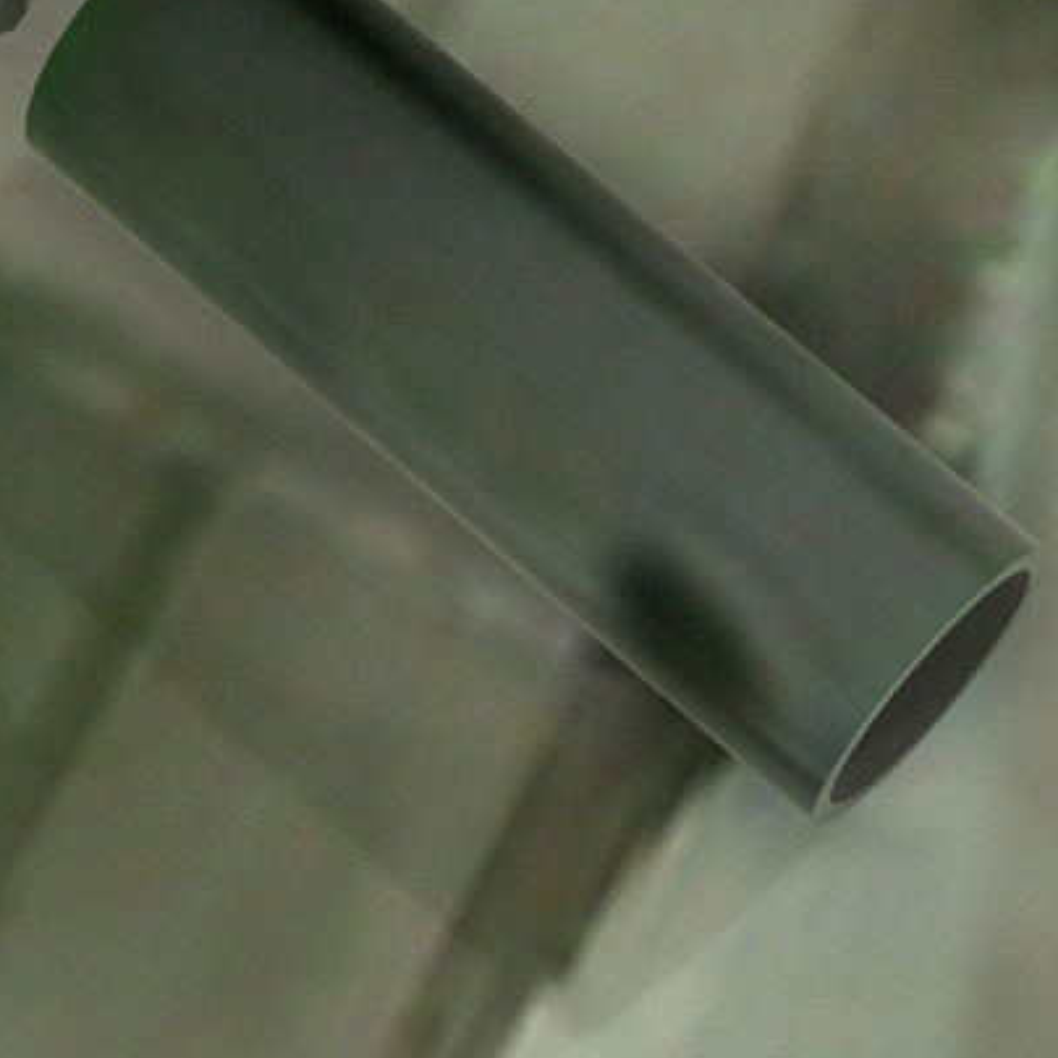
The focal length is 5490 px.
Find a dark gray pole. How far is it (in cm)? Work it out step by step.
Location: (841, 577)
Edges: (414, 479), (638, 209)
Size in the image = sqrt((638 - 414)^2 + (479 - 209)^2) = 351 px
True size ≈ 2.6 cm
Distance = focal length * true size / size in the image = 5490 * 2.6 / 351 = 40.7 cm
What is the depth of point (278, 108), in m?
0.407
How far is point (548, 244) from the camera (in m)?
0.403
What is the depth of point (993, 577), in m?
0.393
